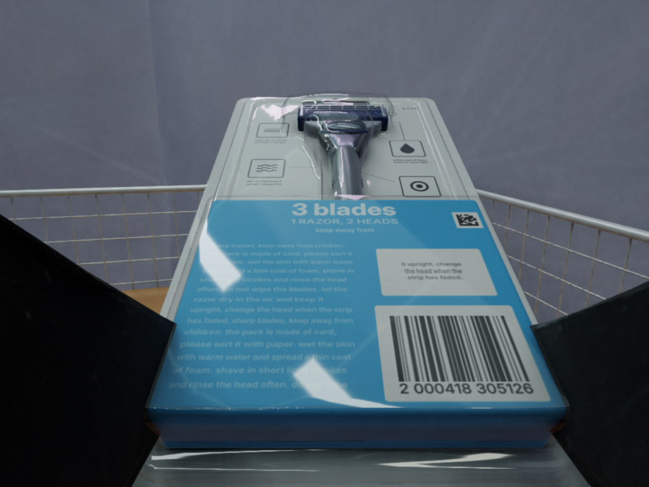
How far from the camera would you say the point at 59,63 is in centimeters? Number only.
61
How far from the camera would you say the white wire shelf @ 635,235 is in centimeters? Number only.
17
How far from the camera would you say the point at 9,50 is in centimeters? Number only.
57
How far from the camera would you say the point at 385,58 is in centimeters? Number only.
36
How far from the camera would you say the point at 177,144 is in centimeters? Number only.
68
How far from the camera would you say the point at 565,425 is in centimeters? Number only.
8
